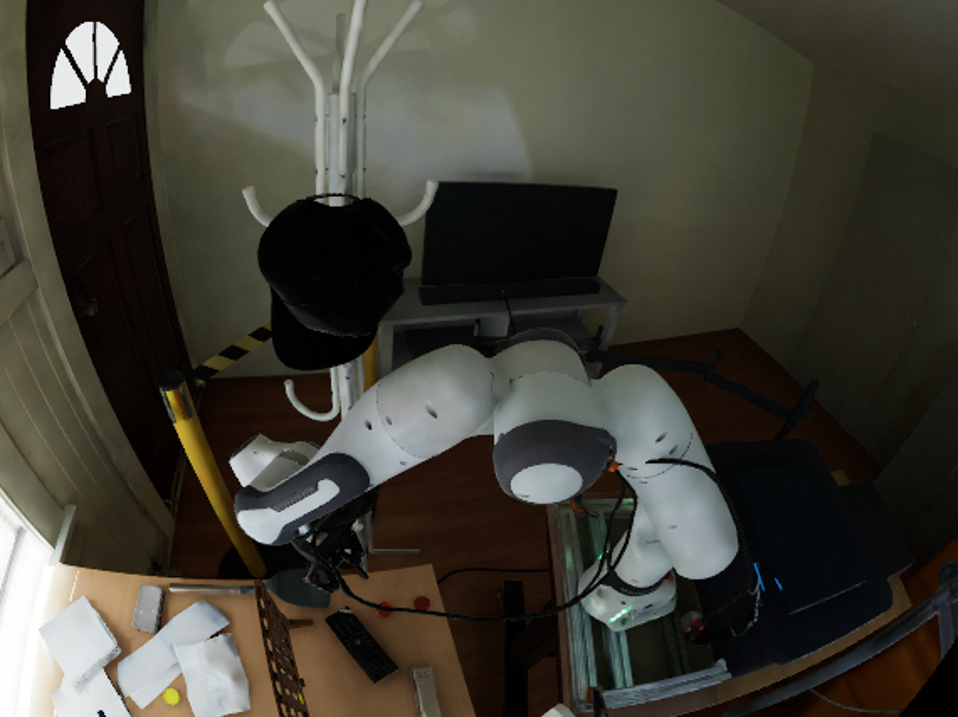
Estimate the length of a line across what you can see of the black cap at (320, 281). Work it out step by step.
Real size ≈ 18.1 cm
Opposite edges: (271, 290), (408, 266)
Apparent size = sqrt((408 - 271)^2 + (290 - 266)^2) = 139 px
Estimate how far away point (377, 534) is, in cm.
155.9
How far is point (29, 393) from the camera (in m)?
0.697
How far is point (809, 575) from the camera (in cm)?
47.7
